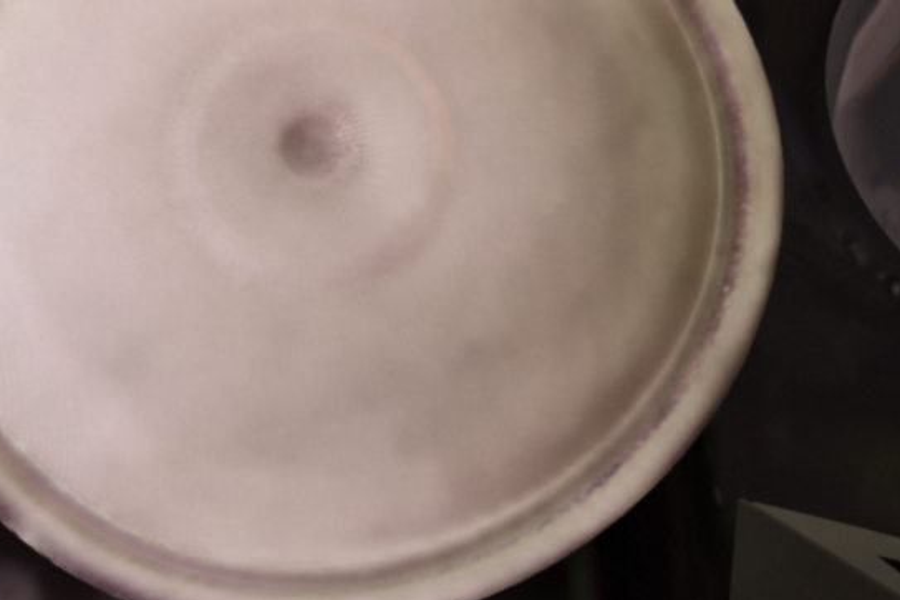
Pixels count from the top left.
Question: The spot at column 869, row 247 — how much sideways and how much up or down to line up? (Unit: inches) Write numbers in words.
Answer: four inches right / zero inches up

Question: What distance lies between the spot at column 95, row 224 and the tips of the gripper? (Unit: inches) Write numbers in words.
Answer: two inches

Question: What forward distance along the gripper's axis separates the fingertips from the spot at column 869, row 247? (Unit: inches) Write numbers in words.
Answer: five inches

